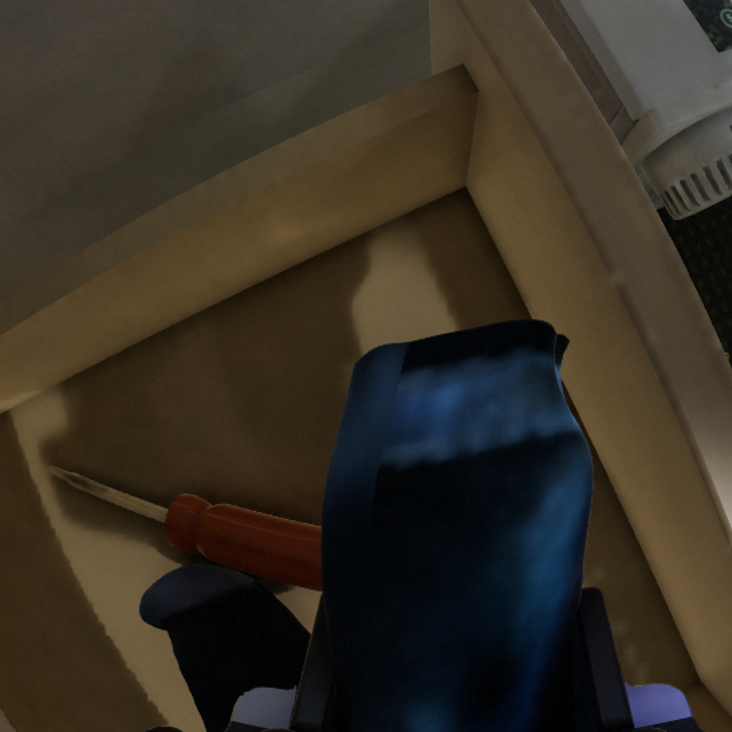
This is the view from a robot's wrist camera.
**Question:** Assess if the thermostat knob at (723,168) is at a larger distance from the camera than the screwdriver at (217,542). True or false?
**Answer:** False.

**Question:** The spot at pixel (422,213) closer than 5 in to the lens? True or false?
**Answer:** False.

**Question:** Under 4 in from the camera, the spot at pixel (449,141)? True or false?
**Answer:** False.

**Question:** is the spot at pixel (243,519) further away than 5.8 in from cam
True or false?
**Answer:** True.

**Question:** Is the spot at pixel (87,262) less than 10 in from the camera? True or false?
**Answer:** True.

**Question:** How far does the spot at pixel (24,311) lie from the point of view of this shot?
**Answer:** Approximately 6.3 in.

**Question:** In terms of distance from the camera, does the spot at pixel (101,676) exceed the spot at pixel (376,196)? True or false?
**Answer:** True.

